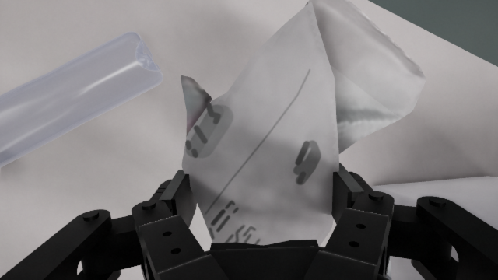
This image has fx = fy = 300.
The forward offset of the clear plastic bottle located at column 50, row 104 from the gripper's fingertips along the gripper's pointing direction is 146 mm.
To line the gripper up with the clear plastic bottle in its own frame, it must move 19 mm up.
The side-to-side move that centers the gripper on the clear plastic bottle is 200 mm left.
